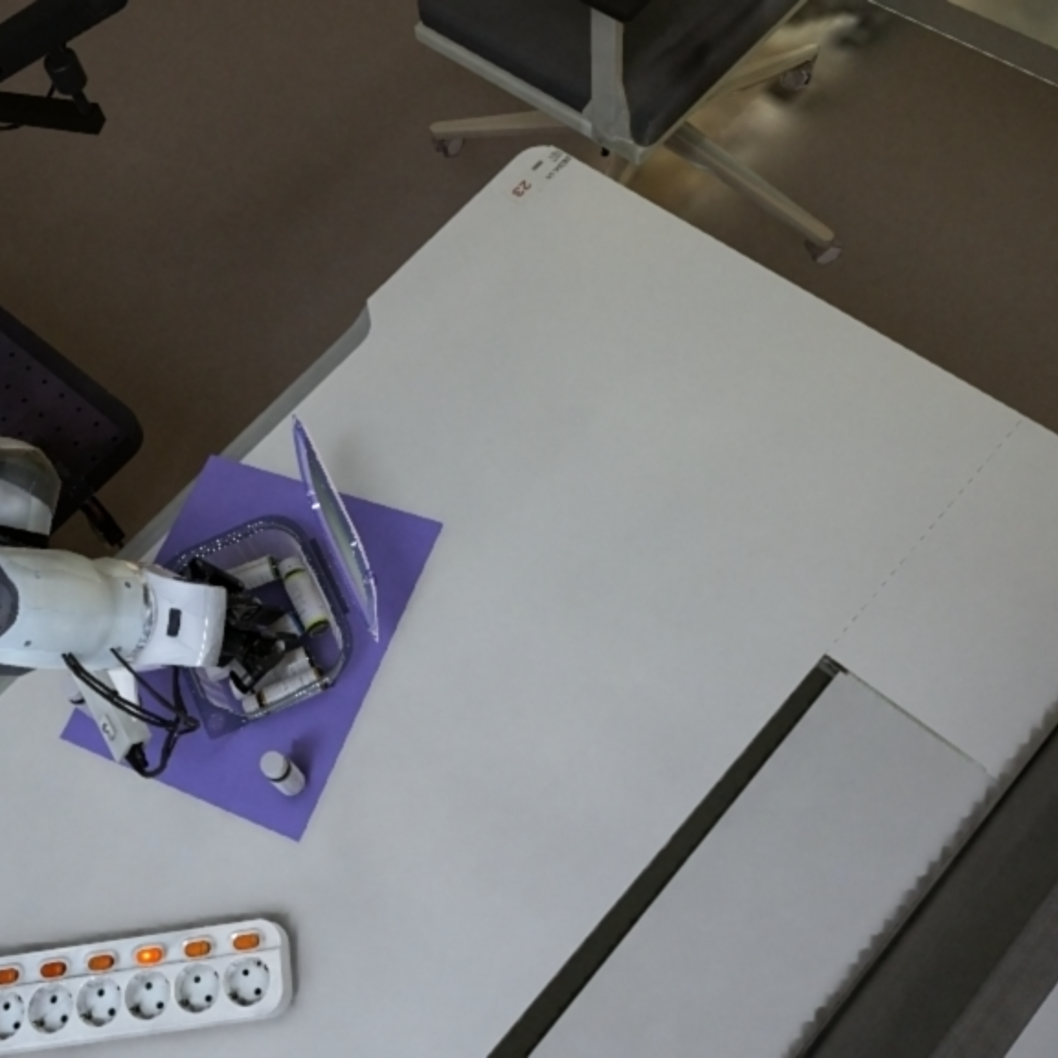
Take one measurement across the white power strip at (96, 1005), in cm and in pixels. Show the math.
True size ≈ 7.8 cm
Endpoints: (88, 944), (102, 1041)
Size in the image = sqrt((102 - 88)^2 + (1041 - 944)^2) = 98 px
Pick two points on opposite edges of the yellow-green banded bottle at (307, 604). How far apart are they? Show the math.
True size ≈ 8.1 cm
Endpoints: (285, 558), (321, 633)
Size in the image = sqrt((321 - 285)^2 + (633 - 558)^2) = 83 px
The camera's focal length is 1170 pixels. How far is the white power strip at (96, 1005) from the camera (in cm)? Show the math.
Distance from the camera = focal length * true size / size in the image = 1170 * 7.8 / 98 = 93.1 cm
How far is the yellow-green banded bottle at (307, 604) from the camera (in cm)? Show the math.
Distance from the camera = focal length * true size / size in the image = 1170 * 8.1 / 83 = 114.2 cm
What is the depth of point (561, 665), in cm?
107.0
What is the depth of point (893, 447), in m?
1.108
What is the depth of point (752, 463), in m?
1.124
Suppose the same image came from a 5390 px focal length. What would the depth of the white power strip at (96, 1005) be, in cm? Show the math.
Distance from the camera = focal length * true size / size in the image = 5390 * 7.8 / 98 = 429.0 cm
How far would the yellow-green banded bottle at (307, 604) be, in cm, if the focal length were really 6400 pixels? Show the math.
Distance from the camera = focal length * true size / size in the image = 6400 * 8.1 / 83 = 624.6 cm
